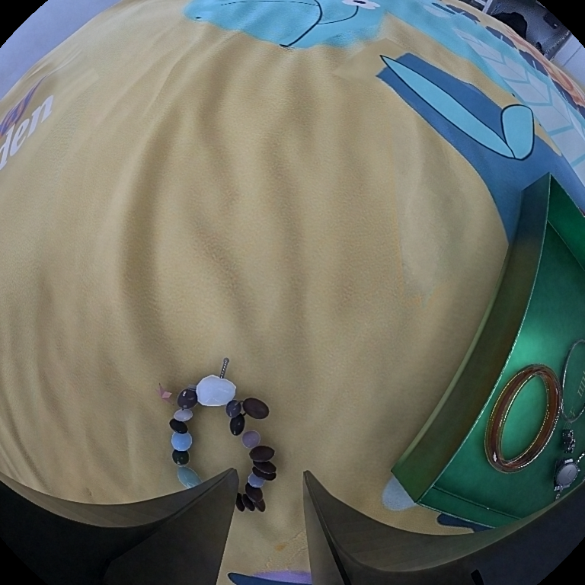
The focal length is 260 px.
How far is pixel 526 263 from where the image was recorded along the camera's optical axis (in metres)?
0.104

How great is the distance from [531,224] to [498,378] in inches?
4.06

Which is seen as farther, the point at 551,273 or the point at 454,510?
the point at 551,273

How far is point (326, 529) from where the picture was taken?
42mm

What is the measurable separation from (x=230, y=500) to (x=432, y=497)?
9.7cm

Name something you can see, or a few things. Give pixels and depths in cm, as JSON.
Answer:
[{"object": "thin silver bangle", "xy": [563, 371], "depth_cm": 11.3}, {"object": "bead bracelet", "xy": [225, 392], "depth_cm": 10.7}, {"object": "reddish-brown bangle", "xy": [497, 462], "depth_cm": 9.8}]

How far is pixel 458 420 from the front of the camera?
0.094 meters

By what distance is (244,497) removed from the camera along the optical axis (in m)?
0.104

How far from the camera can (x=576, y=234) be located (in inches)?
4.59

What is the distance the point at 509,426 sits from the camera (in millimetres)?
112

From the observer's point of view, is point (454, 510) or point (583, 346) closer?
point (454, 510)

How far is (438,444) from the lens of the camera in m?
0.095

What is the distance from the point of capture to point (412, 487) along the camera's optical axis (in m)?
0.088

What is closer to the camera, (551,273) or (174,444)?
(174,444)

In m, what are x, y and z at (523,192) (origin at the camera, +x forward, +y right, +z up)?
(0.134, 0.175, 0.076)

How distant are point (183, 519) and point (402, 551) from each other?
0.169 feet

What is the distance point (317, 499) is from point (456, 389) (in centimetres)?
9.3

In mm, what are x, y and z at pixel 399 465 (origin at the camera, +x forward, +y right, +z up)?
(109, 56, -90)
